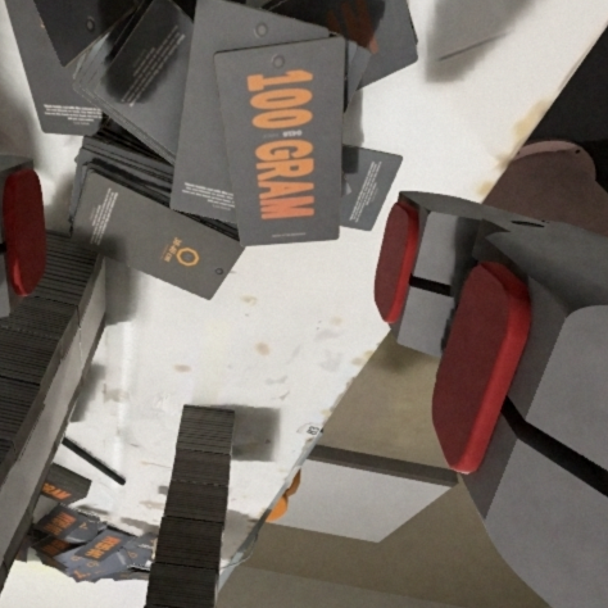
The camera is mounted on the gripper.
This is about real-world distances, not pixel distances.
Determine the distance from pixel (136,252) to pixel (249,327).
Answer: about 4.9 in
Looking at this photo, is the dark grey card seen at (290,189) or pixel (249,327) farther from where the picture was taken?
Answer: pixel (249,327)
Work out whether pixel (92,520) or pixel (366,384) is the more distant one.
Answer: pixel (366,384)
